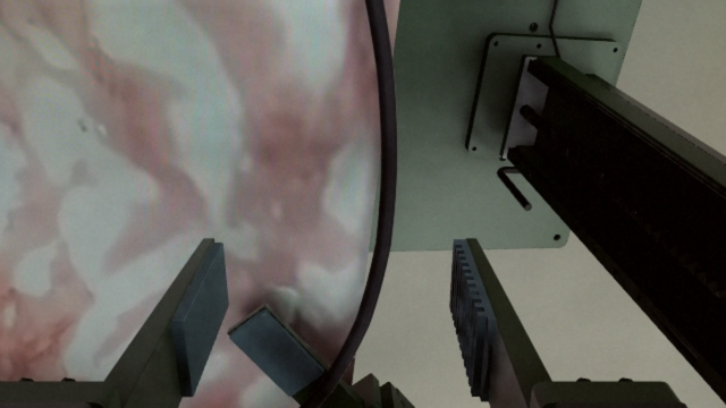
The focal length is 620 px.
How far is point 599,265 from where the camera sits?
4.478ft

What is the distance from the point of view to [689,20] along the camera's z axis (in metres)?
1.109

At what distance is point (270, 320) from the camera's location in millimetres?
295

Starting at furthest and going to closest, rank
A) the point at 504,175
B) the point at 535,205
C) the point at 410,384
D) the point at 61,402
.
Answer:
the point at 410,384
the point at 535,205
the point at 504,175
the point at 61,402

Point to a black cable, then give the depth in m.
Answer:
(391, 154), 0.271 m

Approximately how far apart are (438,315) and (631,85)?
0.606 m

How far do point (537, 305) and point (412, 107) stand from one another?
0.738 metres

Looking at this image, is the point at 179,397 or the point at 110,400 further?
the point at 179,397

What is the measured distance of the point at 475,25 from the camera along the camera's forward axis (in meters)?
0.792

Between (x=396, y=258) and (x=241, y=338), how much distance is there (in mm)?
964

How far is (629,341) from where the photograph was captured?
150.8 cm

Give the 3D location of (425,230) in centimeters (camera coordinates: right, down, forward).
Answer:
(9.6, 4.0, 93.9)

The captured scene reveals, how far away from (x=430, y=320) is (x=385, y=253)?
3.611ft

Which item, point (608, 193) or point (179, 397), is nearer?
point (179, 397)

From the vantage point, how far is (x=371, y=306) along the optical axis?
11.51 inches

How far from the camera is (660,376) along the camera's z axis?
62.94 inches

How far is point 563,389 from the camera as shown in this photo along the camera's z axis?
11.3cm

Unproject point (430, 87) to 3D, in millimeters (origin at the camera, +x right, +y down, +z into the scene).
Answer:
(90, -155, 824)
